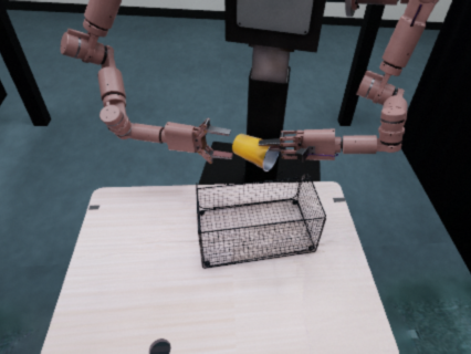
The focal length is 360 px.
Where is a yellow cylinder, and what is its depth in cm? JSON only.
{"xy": [239, 146], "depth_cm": 99.0}
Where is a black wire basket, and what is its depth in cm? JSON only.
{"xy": [228, 263], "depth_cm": 96.4}
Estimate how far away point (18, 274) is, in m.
1.58
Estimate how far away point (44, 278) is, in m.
1.58
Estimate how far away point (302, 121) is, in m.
2.64
